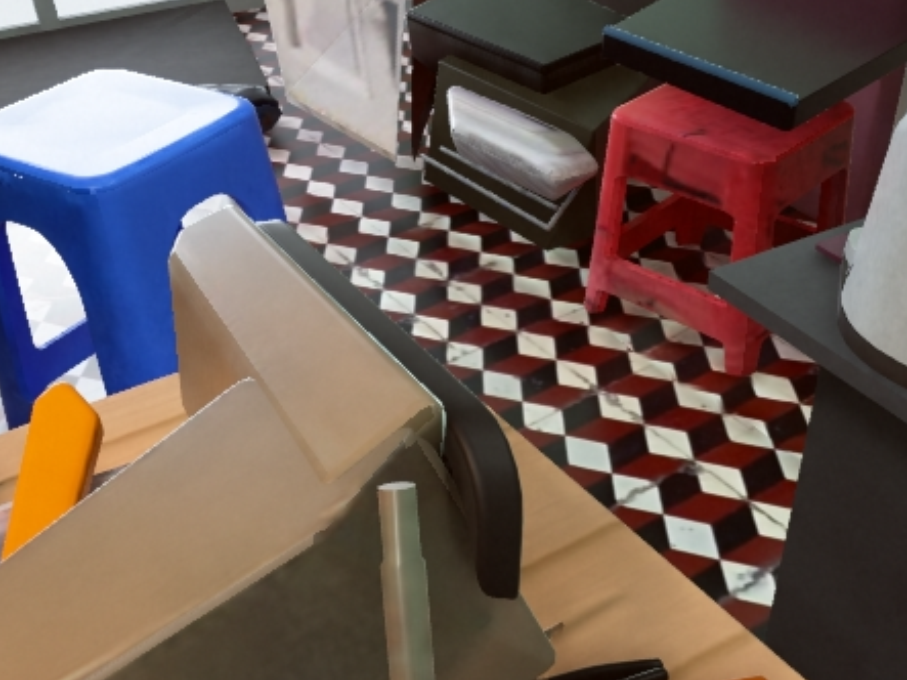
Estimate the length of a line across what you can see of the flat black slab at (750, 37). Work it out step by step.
Real size ≈ 36.5 cm
Edges: (638, 11), (891, 71)
Size in the image = sqrt((891 - 638)^2 + (71 - 11)^2) = 260 px
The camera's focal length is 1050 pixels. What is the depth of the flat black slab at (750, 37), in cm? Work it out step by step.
Depth = focal length * real size / size in the image = 1050 * 36.5 / 260 = 147.4 cm
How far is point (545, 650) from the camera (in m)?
0.267
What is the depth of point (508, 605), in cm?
25.8
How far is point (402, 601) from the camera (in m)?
0.183
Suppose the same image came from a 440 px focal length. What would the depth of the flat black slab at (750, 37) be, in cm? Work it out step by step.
Depth = focal length * real size / size in the image = 440 * 36.5 / 260 = 61.8 cm
